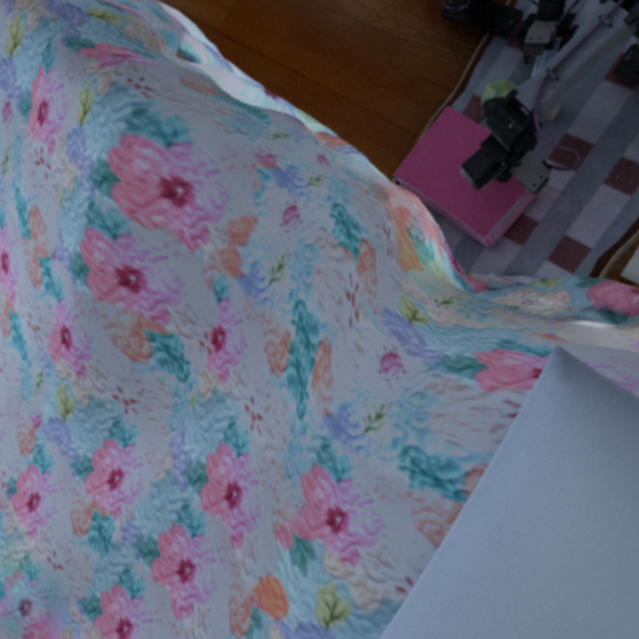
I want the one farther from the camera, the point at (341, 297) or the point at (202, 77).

The point at (202, 77).

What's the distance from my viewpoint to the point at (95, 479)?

99.3 centimeters.

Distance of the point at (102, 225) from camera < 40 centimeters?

No.

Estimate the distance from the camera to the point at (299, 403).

82.5 centimeters.

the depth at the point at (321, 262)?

84.0 centimeters.

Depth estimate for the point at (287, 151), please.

88.5 centimeters.

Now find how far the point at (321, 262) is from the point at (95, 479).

61.2 centimeters.

